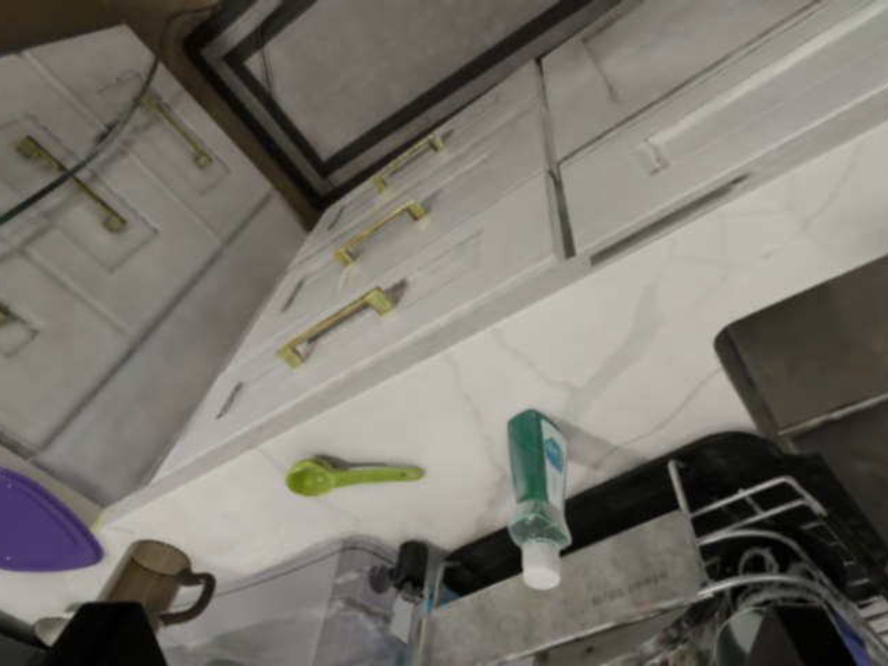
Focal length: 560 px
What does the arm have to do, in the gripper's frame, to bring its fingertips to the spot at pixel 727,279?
Right 167 millimeters, down 58 millimeters and forward 270 millimeters
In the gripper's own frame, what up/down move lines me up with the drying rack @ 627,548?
Down 245 millimeters
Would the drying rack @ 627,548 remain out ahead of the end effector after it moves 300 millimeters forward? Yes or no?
No
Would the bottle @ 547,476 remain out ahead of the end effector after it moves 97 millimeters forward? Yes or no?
Yes
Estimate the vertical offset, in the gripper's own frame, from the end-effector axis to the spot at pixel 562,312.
Down 87 millimeters
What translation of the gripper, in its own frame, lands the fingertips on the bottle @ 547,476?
Right 55 millimeters, down 194 millimeters and forward 238 millimeters
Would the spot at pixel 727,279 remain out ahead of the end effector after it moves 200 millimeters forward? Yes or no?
Yes
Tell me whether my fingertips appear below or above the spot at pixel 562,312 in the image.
Below
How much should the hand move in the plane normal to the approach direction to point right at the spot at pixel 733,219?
Right 159 millimeters and down 17 millimeters
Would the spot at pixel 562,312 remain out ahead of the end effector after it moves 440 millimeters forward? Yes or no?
No
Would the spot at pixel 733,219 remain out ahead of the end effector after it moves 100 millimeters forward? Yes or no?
Yes
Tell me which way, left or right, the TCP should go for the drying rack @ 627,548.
Right
